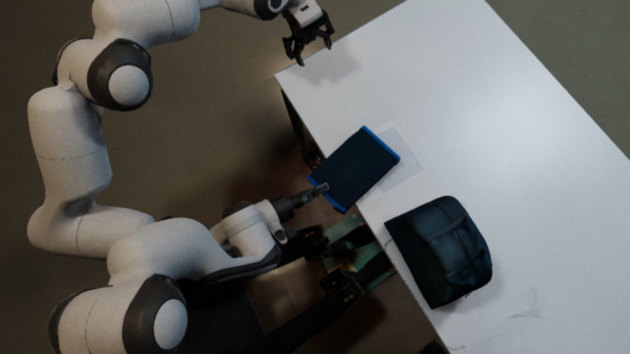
Question: What's the camera depth reading for the dark blue bag at pixel x=454, y=250, in m? Round it. Just the number.
Answer: 0.9

Question: Which one is closer up, the surface at x=629, y=104 or the surface at x=47, y=188?
Answer: surface at x=47, y=188

Question: How far is the surface at x=148, y=335 from me, looking through this camera, in m? Round it. Just the number.
Answer: 0.5

Question: I'm trying to tell which is farther from the camera, the surface at x=128, y=138 or the surface at x=619, y=277.
Answer: surface at x=128, y=138

